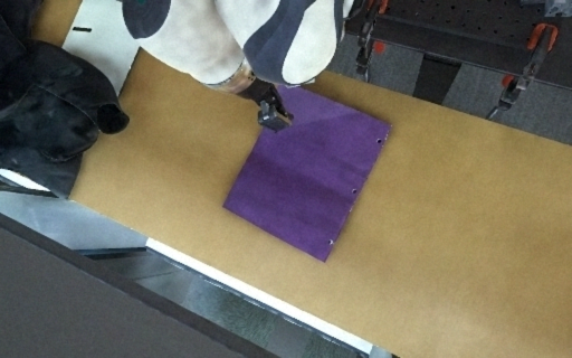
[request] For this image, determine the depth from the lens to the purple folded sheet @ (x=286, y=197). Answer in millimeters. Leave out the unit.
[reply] 793
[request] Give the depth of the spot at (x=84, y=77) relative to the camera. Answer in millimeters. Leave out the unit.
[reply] 861
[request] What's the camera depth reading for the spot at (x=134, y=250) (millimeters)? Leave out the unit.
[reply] 1577
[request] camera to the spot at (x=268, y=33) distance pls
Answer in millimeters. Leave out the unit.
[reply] 356
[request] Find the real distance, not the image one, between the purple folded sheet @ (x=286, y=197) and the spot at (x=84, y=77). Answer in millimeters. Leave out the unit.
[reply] 506
